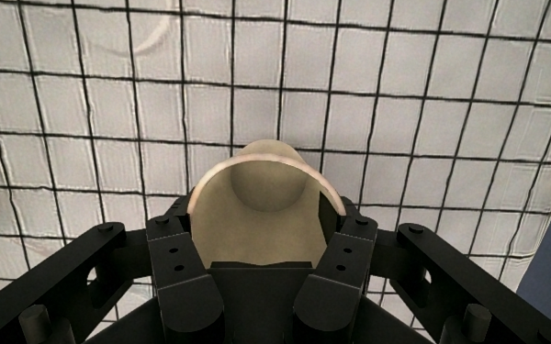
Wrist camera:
For this image, determine the depth of pixel column 269, row 194. Report lengths in millimeters. Return JSON. -> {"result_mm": 200}
How far is pixel column 414, row 227 from where the picture was taken? Report lengths in millimeters. Return JSON. -> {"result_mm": 104}
Is pixel column 228, row 327 located more distant from the camera compared to pixel column 371, row 242? Return JSON. -> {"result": false}
How much deeper does pixel column 247, row 218 sit in the image than pixel column 453, row 311? Report lengths in millimeters. Return JSON. -> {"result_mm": 110}
Please report the distance between the lens and pixel column 221, row 204. Report lengths in millimeters. Return JSON. -> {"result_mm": 169}
